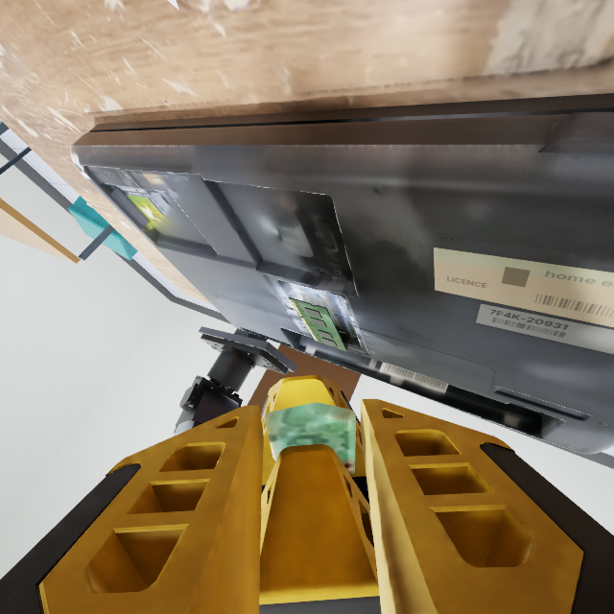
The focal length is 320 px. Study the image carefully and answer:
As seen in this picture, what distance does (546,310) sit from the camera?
0.403 ft

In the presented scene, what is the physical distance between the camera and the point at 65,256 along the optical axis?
3.077 feet

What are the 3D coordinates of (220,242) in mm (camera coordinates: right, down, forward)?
(-57, -42, 211)

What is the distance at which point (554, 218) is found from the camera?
0.091m

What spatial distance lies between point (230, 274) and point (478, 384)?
0.608 ft

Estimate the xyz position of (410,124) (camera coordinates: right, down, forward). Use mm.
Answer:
(33, -59, 105)

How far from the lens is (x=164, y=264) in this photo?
0.405m

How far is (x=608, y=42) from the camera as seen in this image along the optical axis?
0.262 ft

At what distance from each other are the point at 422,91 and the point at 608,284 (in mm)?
85

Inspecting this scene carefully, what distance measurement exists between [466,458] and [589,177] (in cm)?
7.5

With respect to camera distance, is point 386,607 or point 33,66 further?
point 33,66

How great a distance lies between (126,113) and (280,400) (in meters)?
0.188

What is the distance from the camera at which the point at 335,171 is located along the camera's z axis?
0.115m

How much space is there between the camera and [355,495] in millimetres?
97

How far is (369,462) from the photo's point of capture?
3.24 inches

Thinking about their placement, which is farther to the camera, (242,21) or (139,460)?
(242,21)

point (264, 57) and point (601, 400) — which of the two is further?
point (601, 400)
